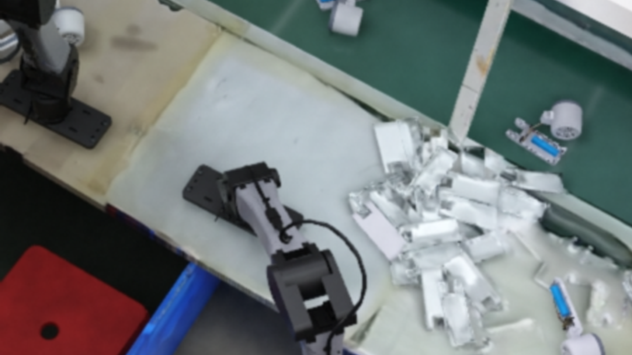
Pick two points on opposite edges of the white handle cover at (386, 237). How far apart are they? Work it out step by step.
Real size ≈ 8.4 cm
Endpoints: (367, 216), (400, 253)
Size in pixels = √((400 - 367)² + (253 - 216)²) = 50 px
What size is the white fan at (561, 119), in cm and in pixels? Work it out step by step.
Real size ≈ 7.0 cm
Endpoints: (541, 119), (581, 119)
Size in pixels = 581 - 541 = 40 px
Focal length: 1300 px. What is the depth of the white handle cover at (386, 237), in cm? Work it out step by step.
Depth = focal length · real size / size in pixels = 1300 · 8.4 / 50 = 218.4 cm
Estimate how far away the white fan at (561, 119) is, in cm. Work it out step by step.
Depth = focal length · real size / size in pixels = 1300 · 7.0 / 40 = 227.5 cm
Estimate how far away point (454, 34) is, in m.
2.428
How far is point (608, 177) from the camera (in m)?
2.305
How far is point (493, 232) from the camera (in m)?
2.187
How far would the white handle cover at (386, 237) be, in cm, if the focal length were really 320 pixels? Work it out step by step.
Depth = focal length · real size / size in pixels = 320 · 8.4 / 50 = 53.8 cm
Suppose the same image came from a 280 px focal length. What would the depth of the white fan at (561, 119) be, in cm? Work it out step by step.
Depth = focal length · real size / size in pixels = 280 · 7.0 / 40 = 49.0 cm
